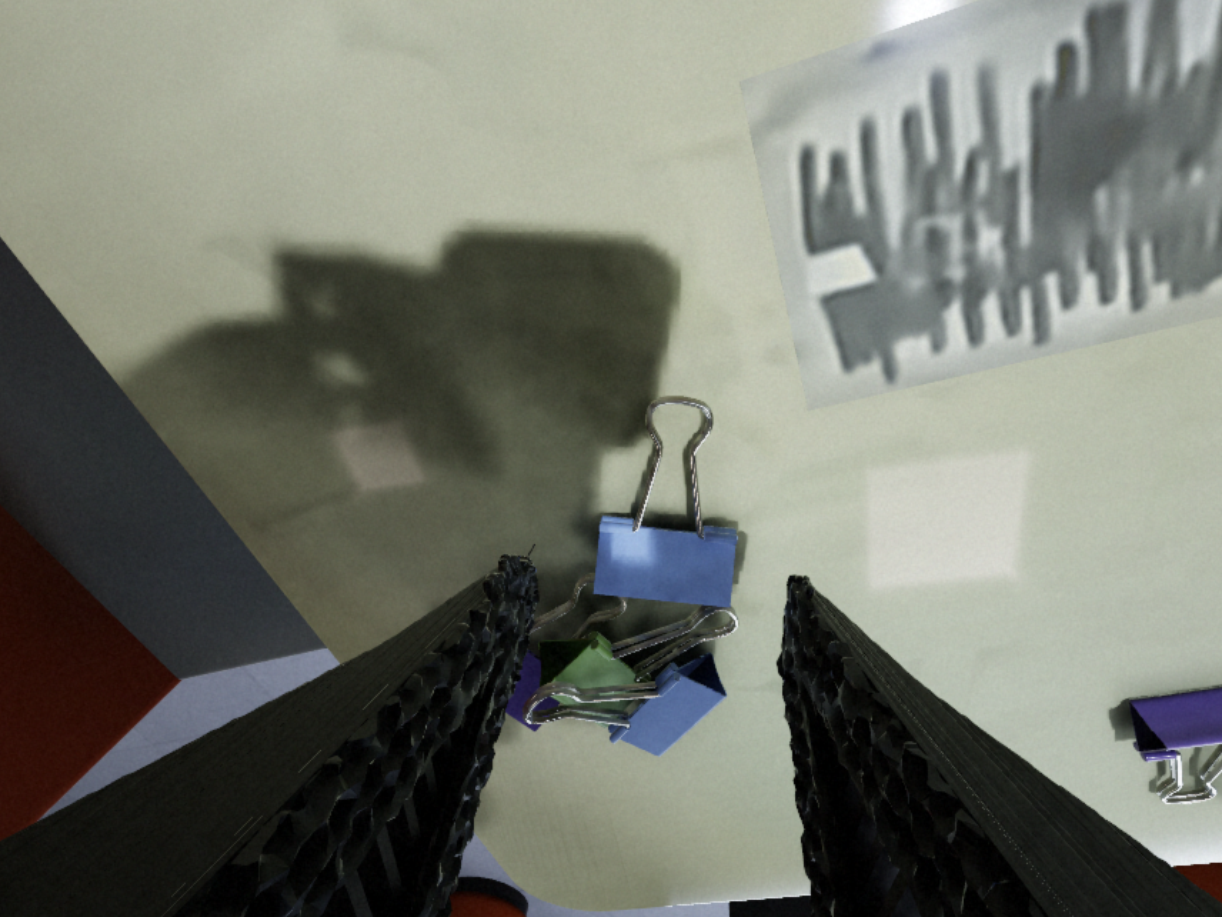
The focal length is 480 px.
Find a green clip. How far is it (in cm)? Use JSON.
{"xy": [604, 669], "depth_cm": 12.4}
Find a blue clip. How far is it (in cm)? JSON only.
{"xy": [631, 547], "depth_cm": 11.3}
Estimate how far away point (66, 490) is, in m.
0.516
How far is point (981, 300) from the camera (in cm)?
9.4
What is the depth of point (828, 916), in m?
0.066
